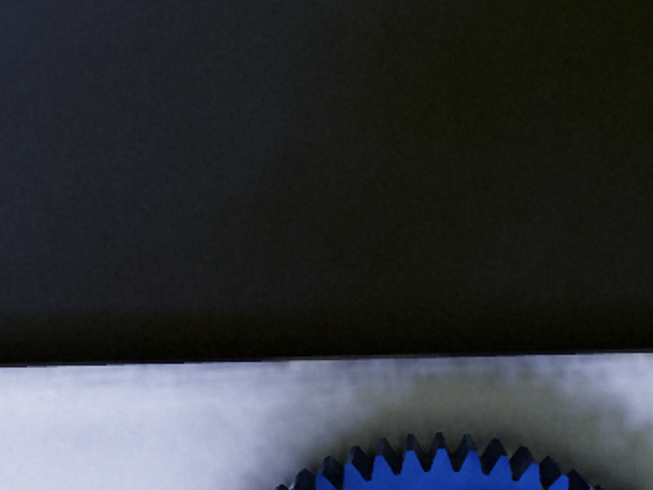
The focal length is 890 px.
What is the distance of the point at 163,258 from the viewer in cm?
11.1

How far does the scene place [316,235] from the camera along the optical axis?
0.109 meters

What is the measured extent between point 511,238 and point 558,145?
0.042 ft

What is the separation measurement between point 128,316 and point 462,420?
0.139 ft

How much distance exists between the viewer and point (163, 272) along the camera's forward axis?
11.1 cm

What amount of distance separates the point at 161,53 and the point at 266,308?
0.112ft

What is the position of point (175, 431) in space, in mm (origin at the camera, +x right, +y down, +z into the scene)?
(-17, 21, 104)

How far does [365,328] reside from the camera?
0.108m

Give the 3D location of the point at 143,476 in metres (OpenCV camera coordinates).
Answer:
(-0.021, 0.026, 0.104)

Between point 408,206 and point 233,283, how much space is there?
0.023 metres

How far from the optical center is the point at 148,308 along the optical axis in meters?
0.111

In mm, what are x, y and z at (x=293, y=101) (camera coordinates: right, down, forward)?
(-4, -18, 110)

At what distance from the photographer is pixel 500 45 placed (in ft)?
0.354

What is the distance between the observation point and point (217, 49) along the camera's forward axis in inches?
4.39

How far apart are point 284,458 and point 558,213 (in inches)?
1.72

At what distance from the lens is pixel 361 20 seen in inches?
4.32

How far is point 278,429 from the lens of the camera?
0.337 feet
